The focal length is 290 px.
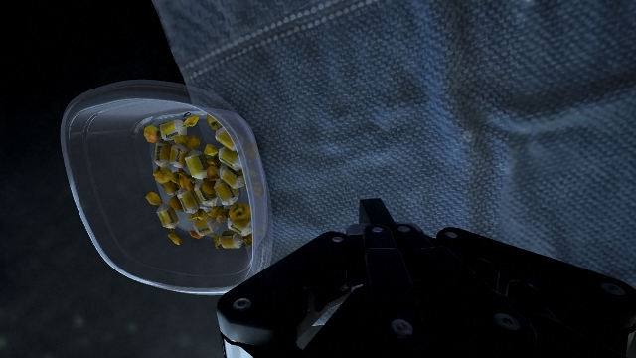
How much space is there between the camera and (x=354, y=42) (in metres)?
0.218

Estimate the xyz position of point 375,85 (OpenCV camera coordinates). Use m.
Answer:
(0.044, -0.072, 0.225)

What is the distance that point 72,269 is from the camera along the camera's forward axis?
0.359 m

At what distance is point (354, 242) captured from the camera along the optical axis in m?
0.126

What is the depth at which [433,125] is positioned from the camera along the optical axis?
22.5cm

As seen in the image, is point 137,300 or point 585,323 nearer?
point 585,323

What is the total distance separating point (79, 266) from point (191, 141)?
24.3 centimetres

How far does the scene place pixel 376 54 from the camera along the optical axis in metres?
0.217

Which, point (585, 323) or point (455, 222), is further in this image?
point (455, 222)

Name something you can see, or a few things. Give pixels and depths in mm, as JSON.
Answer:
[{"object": "sweet", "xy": [167, 174], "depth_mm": 268}]

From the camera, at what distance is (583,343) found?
0.072m

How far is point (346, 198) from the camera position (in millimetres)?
258

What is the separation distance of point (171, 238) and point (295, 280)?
24.4 centimetres

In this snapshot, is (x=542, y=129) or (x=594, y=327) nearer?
(x=594, y=327)

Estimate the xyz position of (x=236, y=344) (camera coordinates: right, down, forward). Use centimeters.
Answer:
(-2.3, 4.6, 8.2)

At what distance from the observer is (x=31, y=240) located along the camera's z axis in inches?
14.00

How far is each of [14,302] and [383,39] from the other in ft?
1.849

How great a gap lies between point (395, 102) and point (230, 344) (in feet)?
0.637
